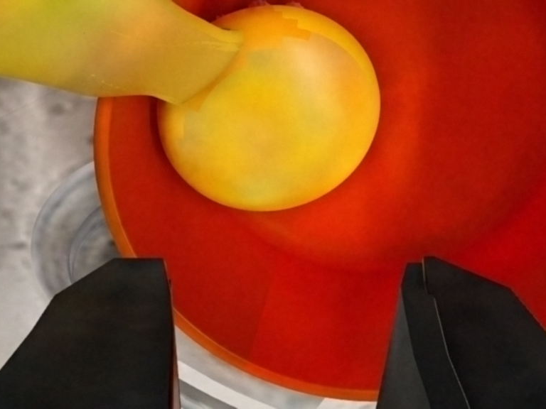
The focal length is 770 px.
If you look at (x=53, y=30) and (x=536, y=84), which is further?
(x=536, y=84)

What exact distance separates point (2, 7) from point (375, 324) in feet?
0.309

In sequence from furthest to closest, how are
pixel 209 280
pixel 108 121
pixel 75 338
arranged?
pixel 209 280 > pixel 108 121 > pixel 75 338

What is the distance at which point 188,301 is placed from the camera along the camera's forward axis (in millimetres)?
138

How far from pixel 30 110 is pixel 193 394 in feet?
0.217

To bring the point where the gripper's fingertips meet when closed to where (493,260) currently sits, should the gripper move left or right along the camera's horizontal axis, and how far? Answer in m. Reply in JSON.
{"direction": "right", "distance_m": 0.042}

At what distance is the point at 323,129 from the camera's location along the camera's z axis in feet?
0.440

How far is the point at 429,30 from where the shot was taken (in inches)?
5.78

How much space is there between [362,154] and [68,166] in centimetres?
6.5

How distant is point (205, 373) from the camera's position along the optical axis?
0.467 feet

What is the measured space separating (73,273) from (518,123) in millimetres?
98

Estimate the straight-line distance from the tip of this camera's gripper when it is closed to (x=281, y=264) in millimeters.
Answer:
76

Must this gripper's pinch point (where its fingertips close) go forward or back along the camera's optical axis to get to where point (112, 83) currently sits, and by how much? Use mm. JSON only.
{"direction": "forward", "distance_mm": 19}

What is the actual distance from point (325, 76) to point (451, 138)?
0.127ft

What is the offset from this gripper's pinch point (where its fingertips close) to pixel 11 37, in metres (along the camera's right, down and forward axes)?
(-0.033, -0.036, 0.005)

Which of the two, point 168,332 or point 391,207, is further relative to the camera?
point 391,207

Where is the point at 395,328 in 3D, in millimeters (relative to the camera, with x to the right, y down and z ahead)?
(13, 13, 80)

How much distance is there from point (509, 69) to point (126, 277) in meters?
0.099

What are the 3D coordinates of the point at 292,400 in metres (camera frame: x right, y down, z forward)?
(0.004, 0.036, 0.142)

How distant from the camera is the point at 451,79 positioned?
0.493 feet

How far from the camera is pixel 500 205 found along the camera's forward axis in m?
0.160

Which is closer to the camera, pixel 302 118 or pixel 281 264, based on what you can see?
pixel 302 118

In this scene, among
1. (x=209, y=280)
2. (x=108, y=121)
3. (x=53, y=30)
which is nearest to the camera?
(x=53, y=30)

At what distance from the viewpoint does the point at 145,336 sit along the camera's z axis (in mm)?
68

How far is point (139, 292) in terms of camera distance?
0.075 metres

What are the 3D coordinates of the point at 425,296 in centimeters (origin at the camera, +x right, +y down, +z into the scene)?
(1.5, 0.9, 7.4)

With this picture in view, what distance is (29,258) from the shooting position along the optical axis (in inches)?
6.93
